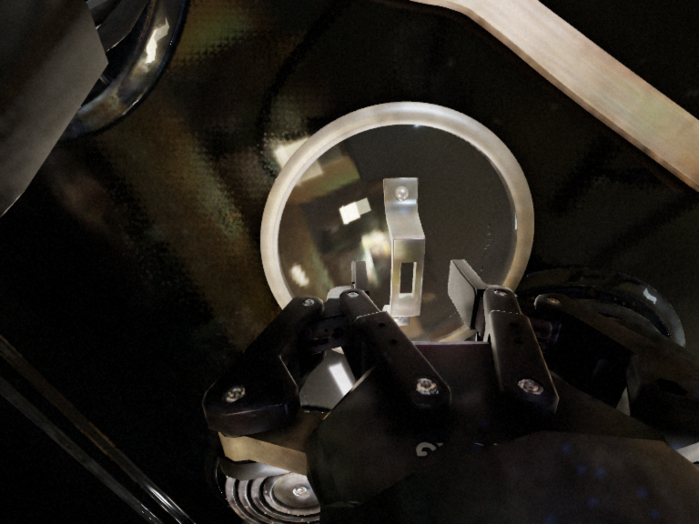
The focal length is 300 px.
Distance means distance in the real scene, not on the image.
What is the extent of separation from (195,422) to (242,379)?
240mm

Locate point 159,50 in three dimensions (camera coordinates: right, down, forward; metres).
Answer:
(-0.099, -0.111, 0.155)

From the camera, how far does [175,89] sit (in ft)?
0.543

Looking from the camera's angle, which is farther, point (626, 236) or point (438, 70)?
point (626, 236)

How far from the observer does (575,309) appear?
111 mm

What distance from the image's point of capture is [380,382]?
83 millimetres

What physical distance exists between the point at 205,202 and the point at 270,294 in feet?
0.248

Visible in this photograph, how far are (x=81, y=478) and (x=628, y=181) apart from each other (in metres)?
0.489

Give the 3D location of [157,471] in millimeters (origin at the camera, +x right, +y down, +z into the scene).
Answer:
(-187, 205, 289)

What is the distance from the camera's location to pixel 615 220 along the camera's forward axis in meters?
0.199

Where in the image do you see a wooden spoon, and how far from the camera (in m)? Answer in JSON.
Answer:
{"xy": [604, 93], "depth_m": 0.162}

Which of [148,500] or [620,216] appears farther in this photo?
[148,500]

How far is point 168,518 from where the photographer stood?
0.307 meters

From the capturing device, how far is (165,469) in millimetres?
288

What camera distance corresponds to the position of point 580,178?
0.188m

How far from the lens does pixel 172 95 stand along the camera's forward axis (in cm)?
16.7

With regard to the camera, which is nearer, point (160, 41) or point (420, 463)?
point (420, 463)

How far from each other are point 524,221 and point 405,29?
13.0cm
